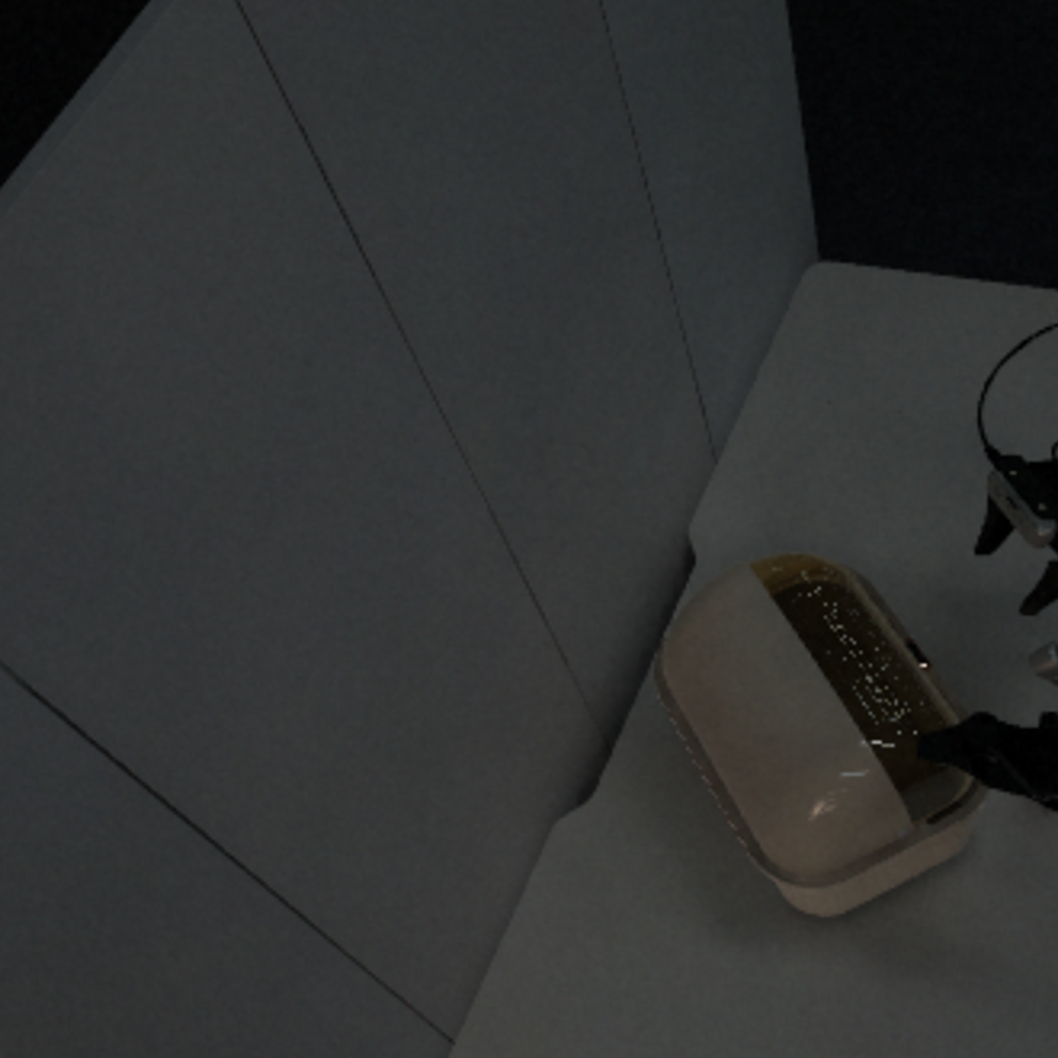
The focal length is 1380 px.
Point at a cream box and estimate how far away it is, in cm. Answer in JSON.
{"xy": [841, 774], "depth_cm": 127.4}
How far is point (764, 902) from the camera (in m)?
1.48
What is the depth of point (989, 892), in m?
1.43
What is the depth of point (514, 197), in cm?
121.1
